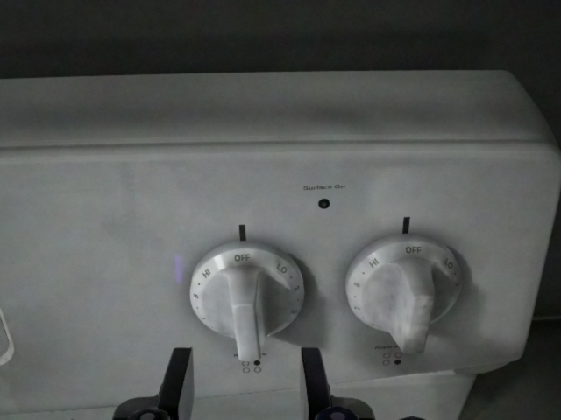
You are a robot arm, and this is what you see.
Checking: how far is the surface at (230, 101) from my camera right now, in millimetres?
~255 mm.
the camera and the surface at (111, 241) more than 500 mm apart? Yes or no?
No.
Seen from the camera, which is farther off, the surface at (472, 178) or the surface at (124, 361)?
The surface at (124, 361).
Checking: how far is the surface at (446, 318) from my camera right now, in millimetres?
~283 mm.
